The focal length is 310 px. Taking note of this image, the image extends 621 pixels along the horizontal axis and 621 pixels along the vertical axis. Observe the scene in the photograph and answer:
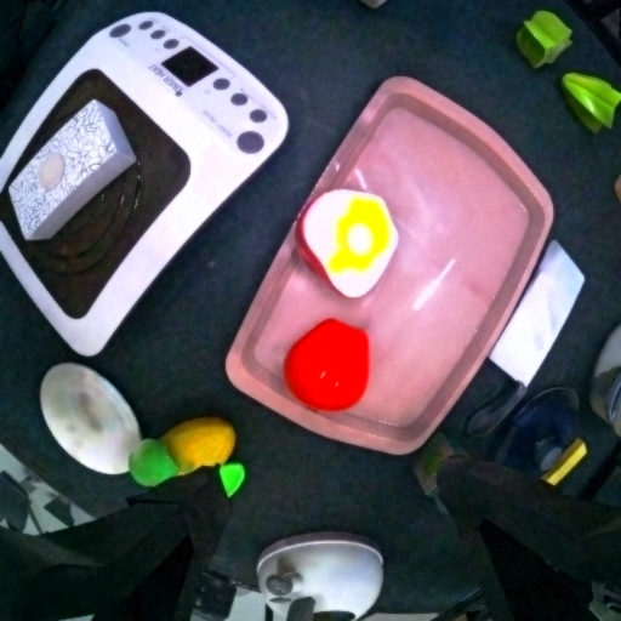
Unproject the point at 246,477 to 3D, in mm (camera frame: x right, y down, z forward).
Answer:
(-48, 127, 211)

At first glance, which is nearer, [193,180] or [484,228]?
[193,180]

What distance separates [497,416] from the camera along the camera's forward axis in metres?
0.194

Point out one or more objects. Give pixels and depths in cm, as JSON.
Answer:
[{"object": "red toy tomato", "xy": [322, 385], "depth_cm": 16.0}, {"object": "dark blue pot lid", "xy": [517, 444], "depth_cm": 20.5}, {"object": "white toy cleaver", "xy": [557, 267], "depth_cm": 18.3}, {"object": "white plate", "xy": [91, 398], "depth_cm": 18.6}, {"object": "white kitchen appliance", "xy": [109, 265], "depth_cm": 13.7}, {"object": "halved toy apple", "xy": [340, 249], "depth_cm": 14.5}]

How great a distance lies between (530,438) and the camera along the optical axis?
205 mm

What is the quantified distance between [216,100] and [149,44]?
0.065m

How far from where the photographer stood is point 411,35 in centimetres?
14.5

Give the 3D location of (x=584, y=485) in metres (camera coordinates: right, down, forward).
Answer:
(0.378, 0.242, 0.262)

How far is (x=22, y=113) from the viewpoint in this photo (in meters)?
0.135

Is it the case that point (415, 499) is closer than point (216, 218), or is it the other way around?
point (216, 218)

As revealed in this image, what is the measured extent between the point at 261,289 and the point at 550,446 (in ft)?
0.892

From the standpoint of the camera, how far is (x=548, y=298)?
0.186 meters

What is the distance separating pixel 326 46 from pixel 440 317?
0.190 m

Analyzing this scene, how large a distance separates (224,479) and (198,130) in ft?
0.753

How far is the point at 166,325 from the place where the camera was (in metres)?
0.181

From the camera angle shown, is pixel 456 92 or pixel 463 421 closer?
pixel 456 92

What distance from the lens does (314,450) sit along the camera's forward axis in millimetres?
207

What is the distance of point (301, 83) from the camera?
0.153 m
